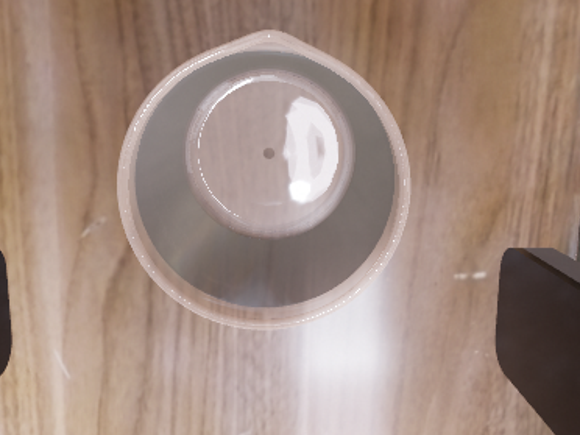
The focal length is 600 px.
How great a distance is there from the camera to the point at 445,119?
0.238 metres

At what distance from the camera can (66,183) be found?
240mm

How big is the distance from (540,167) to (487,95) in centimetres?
3.6

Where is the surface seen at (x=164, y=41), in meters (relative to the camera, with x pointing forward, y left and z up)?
(0.229, 0.049, 0.069)

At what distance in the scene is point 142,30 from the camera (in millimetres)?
228

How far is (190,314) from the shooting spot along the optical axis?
253 mm

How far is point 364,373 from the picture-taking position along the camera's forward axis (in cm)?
25.9

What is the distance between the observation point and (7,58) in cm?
22.9

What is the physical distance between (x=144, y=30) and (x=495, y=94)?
14.0 centimetres

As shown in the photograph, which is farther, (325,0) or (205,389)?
(205,389)

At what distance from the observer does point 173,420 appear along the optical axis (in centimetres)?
26.2

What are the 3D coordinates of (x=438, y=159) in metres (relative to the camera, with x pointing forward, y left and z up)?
(0.241, -0.059, 0.023)

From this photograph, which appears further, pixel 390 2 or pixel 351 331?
pixel 351 331

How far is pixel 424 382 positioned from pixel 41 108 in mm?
196

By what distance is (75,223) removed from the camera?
9.59 inches
